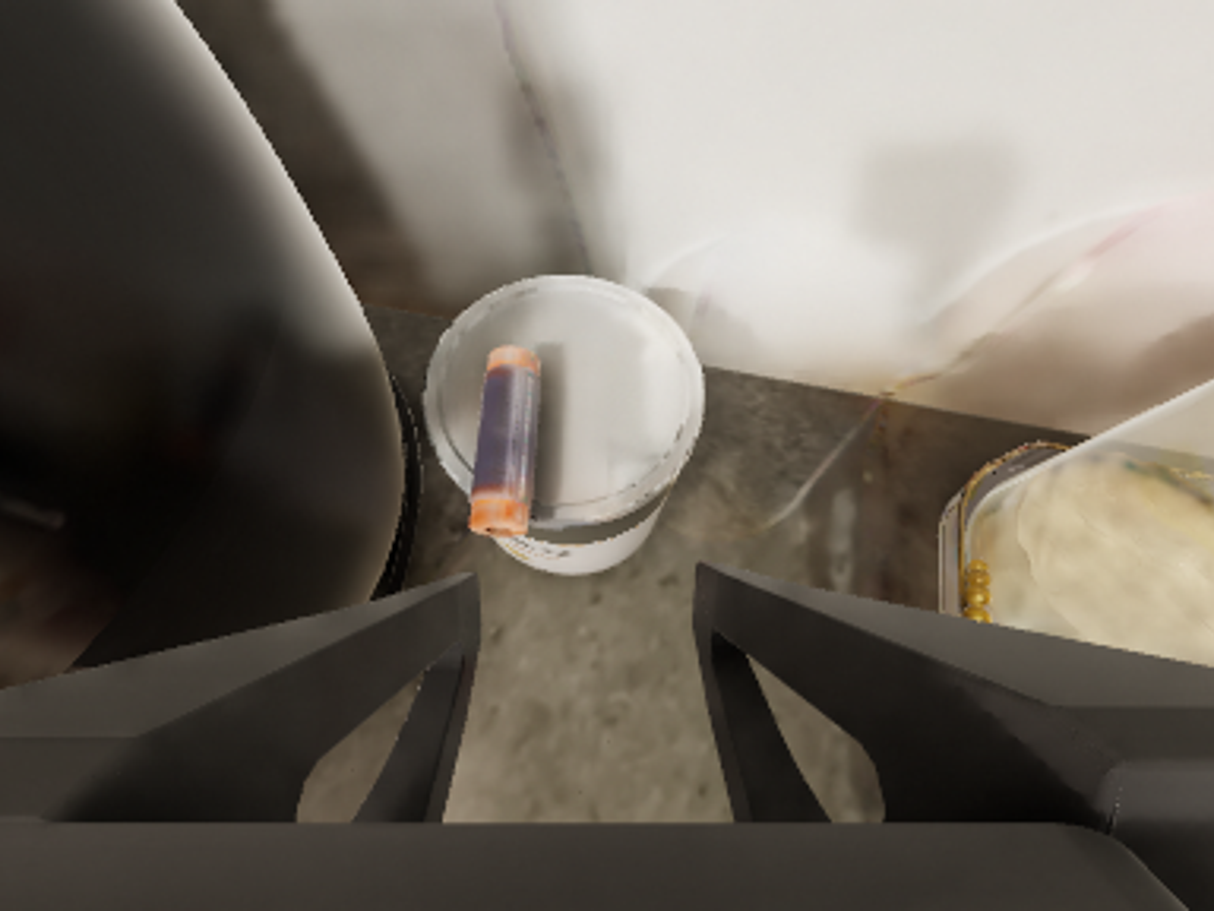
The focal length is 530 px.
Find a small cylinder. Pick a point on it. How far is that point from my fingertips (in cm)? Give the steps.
Where the fingertips would meet: at (586, 601), depth ≈ 10.4 cm
Small cylinder: at (491, 476), depth ≈ 15.0 cm
Ahead = object depth - fingertip depth = 15.0 - 10.4 = 4.6 cm
Right of the fingertips ≈ -2.7 cm
Down from the fingertips ≈ -2.2 cm
Distance = √(ahead² + right² + down²) = √(4.6² + (-2.7)² + (-2.2)²) = 5.8 cm
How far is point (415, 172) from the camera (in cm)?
23.6
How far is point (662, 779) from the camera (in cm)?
22.7
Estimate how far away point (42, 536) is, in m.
0.09
